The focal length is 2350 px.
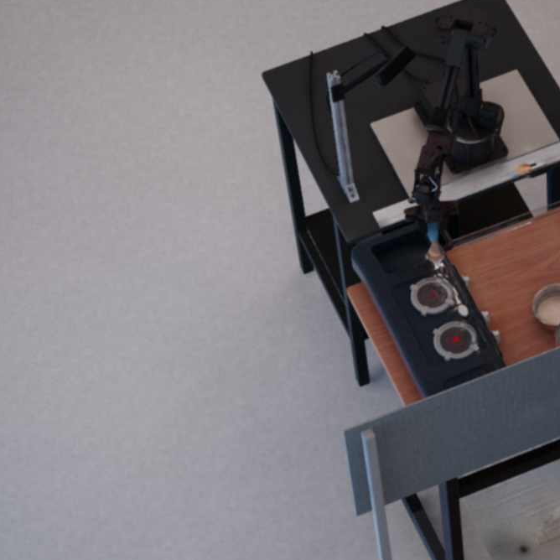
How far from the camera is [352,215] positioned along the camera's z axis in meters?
4.569

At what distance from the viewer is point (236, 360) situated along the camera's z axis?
5214mm

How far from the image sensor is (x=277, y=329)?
5.250m

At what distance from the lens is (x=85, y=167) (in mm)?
5580

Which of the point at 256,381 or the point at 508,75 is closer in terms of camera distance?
the point at 508,75

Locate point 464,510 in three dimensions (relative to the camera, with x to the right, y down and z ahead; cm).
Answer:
(38.7, 48.6, 493.3)

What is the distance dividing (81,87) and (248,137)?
0.453m

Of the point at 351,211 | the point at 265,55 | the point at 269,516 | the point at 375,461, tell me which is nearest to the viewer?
the point at 375,461

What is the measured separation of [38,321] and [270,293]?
53.0 centimetres

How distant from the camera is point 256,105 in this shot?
563.6 cm

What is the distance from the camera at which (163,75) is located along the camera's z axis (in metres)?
5.720

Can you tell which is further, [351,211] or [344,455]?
[344,455]

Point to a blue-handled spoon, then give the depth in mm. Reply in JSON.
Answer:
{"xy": [434, 256], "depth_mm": 4377}

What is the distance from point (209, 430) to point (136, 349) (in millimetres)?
281

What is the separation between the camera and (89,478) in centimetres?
507.6

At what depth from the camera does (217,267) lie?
5.367m

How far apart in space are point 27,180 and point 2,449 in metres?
0.746

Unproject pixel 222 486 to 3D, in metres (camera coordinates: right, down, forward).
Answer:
(-0.123, 0.443, 5.029)

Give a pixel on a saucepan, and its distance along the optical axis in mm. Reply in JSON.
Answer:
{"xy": [554, 301], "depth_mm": 4392}
